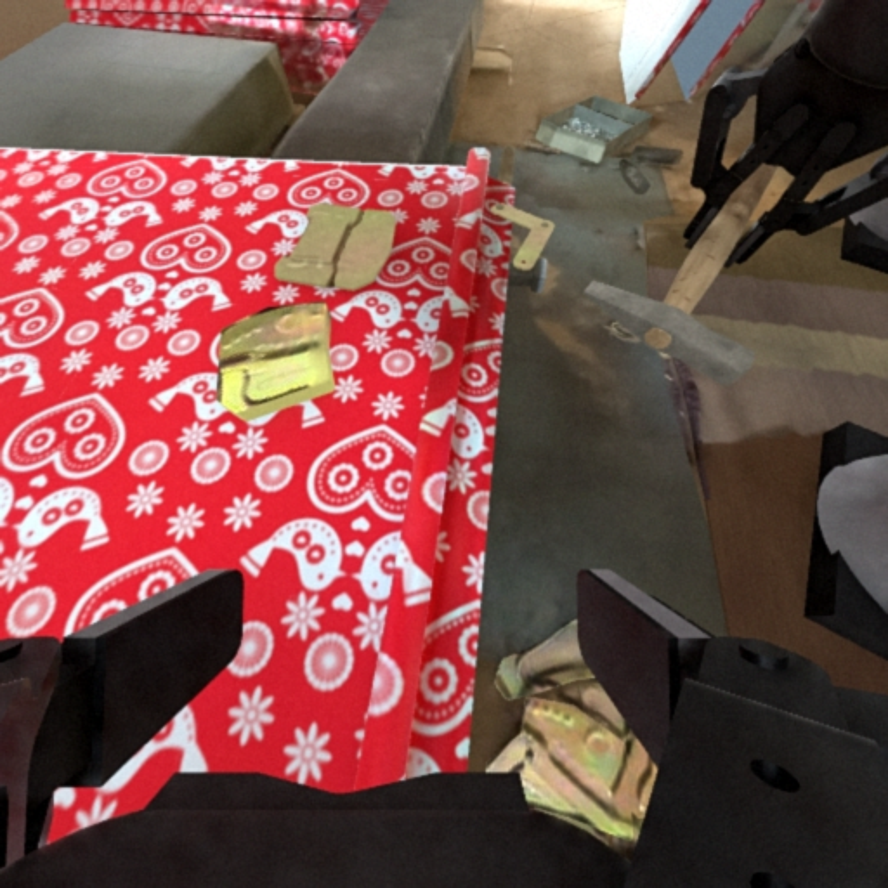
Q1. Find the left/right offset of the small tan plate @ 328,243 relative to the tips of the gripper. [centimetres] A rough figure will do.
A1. 7cm to the left

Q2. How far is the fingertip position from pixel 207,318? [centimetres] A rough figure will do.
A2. 23cm

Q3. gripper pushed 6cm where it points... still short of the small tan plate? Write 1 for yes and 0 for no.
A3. 1

